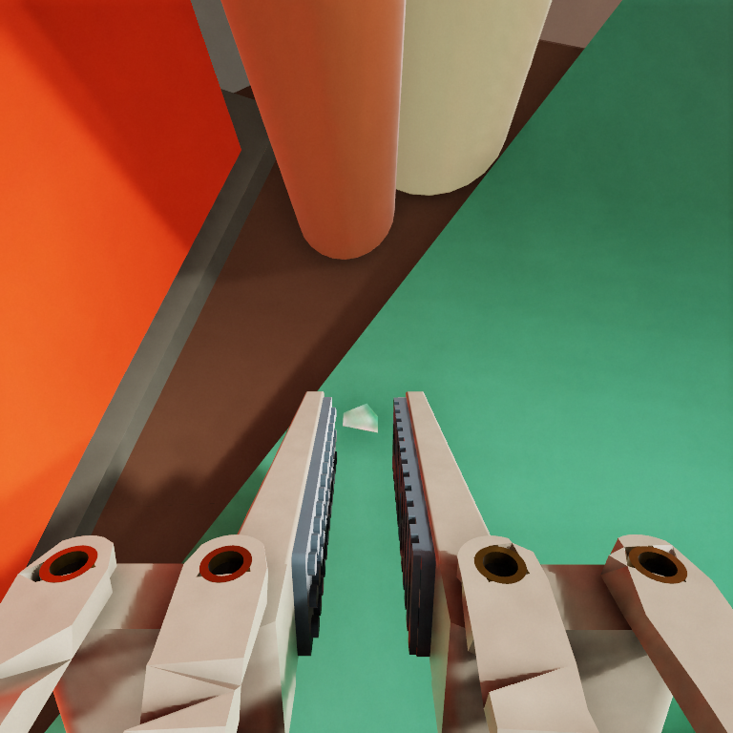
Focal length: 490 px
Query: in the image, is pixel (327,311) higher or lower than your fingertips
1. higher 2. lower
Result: 1. higher
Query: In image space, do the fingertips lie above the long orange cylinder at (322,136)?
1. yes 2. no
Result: 2. no
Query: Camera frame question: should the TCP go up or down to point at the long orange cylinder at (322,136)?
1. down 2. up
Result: 2. up
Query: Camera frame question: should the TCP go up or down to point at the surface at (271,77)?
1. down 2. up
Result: 2. up
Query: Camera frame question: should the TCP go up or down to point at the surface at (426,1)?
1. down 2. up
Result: 2. up
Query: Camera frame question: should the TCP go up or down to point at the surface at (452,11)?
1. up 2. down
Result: 1. up
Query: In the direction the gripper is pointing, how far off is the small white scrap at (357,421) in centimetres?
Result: 2.5 cm
